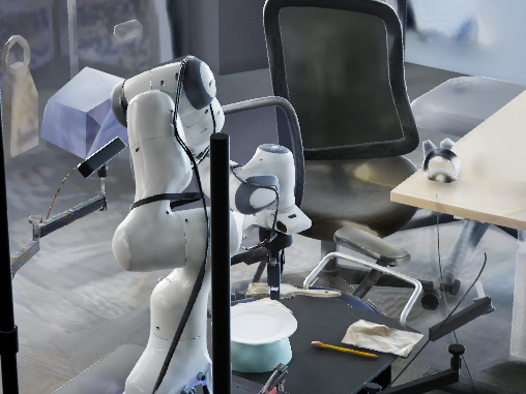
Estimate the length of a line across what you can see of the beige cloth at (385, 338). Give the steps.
Actual size ≈ 16.4 cm
Edge pixels: (347, 330), (414, 345)
Size in pixels = sqrt((414 - 347)^2 + (345 - 330)^2) = 69 px
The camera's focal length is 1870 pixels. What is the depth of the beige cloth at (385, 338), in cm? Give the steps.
Depth = focal length * actual size / size in pixels = 1870 * 16.4 / 69 = 444.5 cm
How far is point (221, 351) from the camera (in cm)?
324.0
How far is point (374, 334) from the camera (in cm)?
431.4
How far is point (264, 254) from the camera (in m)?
5.122
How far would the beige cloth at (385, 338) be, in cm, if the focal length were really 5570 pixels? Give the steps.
Depth = focal length * actual size / size in pixels = 5570 * 16.4 / 69 = 1323.9 cm
